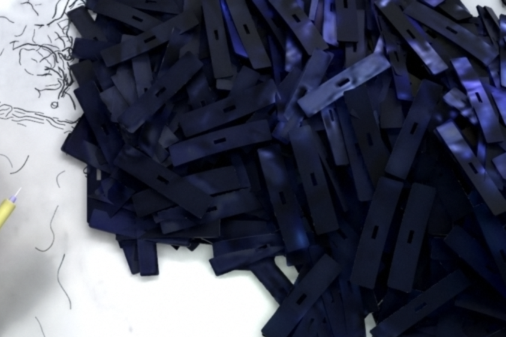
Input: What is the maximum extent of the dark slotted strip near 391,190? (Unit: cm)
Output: Approx. 9.8 cm
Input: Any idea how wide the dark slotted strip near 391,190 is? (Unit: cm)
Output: Approx. 2.1 cm
